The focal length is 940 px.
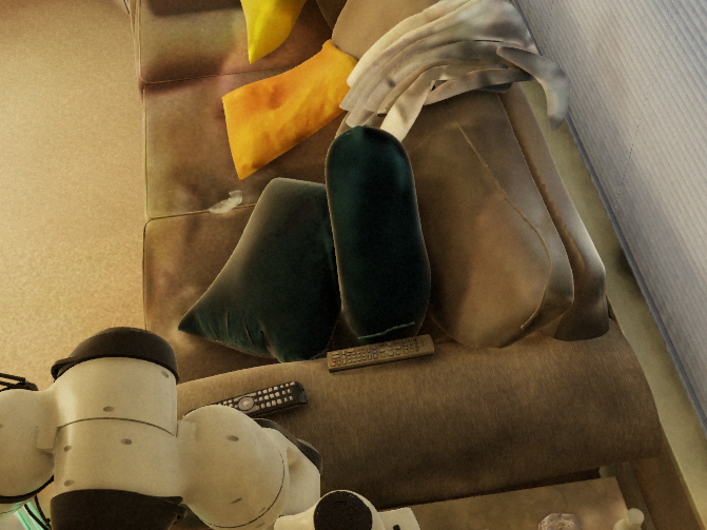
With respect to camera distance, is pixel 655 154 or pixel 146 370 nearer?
pixel 146 370

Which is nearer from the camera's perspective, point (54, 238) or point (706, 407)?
point (706, 407)

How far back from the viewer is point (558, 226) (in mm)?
1713

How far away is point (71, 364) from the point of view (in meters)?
0.895

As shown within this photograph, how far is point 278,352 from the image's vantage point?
5.773ft

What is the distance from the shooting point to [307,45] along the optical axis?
2631mm

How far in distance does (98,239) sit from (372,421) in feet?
4.989

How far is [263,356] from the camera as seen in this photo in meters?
1.867

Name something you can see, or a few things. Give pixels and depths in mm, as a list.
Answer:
- dark cushion [375,229]: 1702 mm
- remote control [388,356]: 1672 mm
- orange cushion [278,101]: 2331 mm

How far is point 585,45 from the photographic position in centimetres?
210.1

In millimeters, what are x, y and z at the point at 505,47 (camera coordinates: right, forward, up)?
(303, 1885, 434)

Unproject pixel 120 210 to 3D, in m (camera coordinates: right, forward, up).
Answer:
(-0.732, 2.930, 0.172)

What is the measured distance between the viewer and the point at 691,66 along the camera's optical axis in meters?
1.612

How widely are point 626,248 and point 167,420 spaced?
137.4 cm

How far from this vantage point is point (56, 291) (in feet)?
8.937

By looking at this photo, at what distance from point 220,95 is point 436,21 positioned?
0.774 m

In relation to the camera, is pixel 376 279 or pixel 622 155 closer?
pixel 376 279

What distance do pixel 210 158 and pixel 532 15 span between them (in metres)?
0.904
